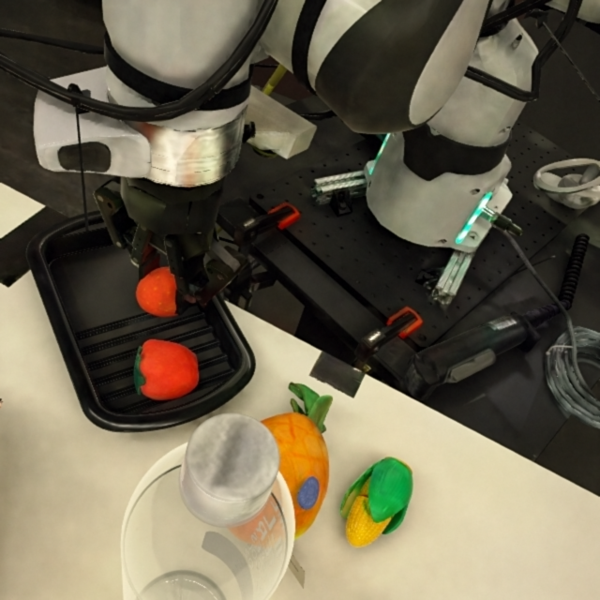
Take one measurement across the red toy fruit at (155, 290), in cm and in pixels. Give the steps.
Actual span ≈ 4.1 cm
Edge pixels: (154, 270), (157, 315)
Span in the image = √((157 − 154)² + (315 − 270)²) = 45 px
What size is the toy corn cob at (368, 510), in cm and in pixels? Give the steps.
Actual span ≈ 7.7 cm
Edge pixels: (345, 534), (411, 469)
Span in the image = √((411 − 345)² + (534 − 469)²) = 93 px
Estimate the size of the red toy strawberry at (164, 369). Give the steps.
Actual span ≈ 5.3 cm
Edge pixels: (134, 369), (197, 369)
Span in the image = 197 − 134 = 63 px
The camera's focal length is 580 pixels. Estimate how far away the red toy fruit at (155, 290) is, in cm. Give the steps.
Depth = focal length × actual span ÷ span in the image = 580 × 4.1 ÷ 45 = 52.8 cm
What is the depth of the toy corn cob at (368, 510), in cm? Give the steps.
Depth = focal length × actual span ÷ span in the image = 580 × 7.7 ÷ 93 = 48.0 cm
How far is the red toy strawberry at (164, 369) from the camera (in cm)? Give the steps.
Depth = focal length × actual span ÷ span in the image = 580 × 5.3 ÷ 63 = 48.8 cm
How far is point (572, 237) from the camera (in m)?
0.871
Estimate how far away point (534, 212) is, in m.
0.870
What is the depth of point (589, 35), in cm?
139.9
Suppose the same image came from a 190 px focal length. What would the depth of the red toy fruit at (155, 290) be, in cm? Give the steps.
Depth = focal length × actual span ÷ span in the image = 190 × 4.1 ÷ 45 = 17.3 cm
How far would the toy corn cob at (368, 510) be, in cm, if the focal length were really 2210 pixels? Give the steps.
Depth = focal length × actual span ÷ span in the image = 2210 × 7.7 ÷ 93 = 183.0 cm
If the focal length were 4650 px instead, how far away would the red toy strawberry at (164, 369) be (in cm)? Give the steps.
Depth = focal length × actual span ÷ span in the image = 4650 × 5.3 ÷ 63 = 391.2 cm
